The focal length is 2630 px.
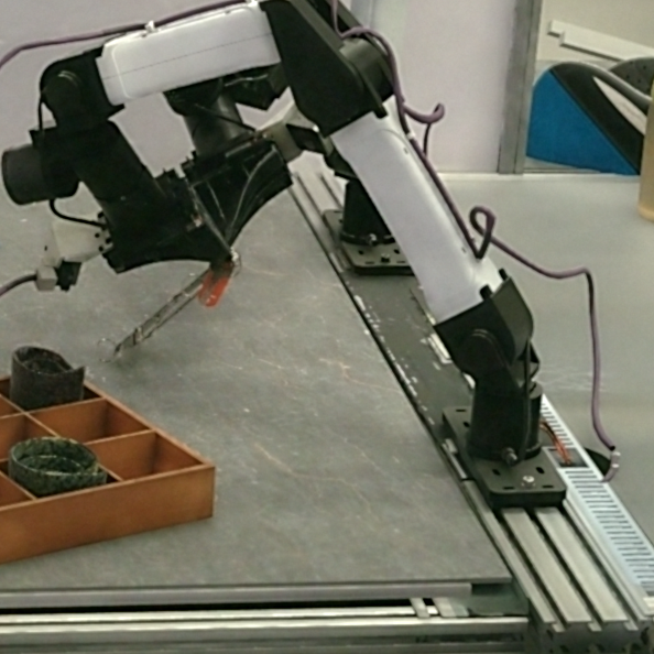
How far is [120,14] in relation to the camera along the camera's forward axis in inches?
123.27

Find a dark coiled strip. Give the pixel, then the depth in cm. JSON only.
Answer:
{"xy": [62, 384], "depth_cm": 232.3}

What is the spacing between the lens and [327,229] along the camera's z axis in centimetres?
305.4

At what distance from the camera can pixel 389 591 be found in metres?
2.15

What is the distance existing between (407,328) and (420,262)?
38.8 centimetres

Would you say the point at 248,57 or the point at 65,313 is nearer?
the point at 248,57

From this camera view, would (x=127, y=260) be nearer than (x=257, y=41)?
No

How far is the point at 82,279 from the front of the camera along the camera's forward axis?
2.81m

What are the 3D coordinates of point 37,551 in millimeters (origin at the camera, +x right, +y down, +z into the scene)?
(-236, 183, 2148)

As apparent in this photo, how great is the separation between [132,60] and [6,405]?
330mm

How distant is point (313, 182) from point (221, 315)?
0.51 meters

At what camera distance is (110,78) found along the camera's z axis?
2366mm

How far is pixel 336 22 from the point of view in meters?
2.35

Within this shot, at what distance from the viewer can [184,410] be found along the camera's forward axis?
8.117 ft

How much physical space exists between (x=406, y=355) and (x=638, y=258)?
1.488 feet

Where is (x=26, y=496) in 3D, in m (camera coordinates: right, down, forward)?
(-0.245, 0.138, 2.145)

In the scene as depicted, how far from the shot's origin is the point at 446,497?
2325 mm

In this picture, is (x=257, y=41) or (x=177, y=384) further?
(x=177, y=384)
